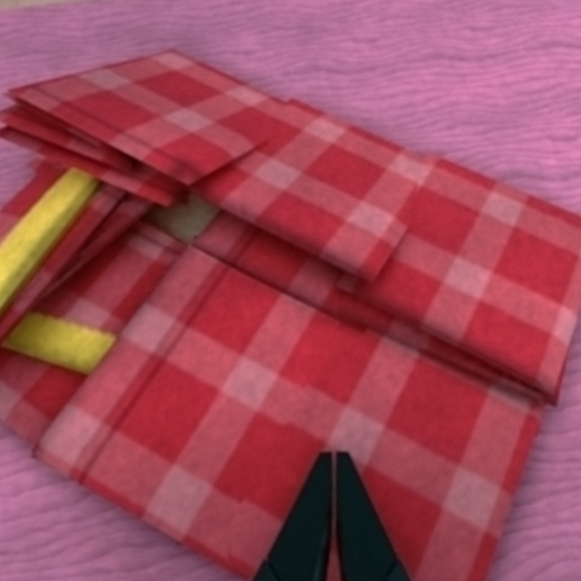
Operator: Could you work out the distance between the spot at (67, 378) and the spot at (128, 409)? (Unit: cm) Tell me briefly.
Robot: Measured in 3D, the distance from the spot at (67, 378) to the spot at (128, 409) is 3.4 cm.
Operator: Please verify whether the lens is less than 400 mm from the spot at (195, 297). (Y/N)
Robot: Y
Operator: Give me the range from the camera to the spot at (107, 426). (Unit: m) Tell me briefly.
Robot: In this image, the depth of the spot at (107, 426) is roughly 0.157 m.
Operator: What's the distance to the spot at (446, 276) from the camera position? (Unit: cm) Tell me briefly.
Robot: The z-distance from the camera to the spot at (446, 276) is 16.6 cm.
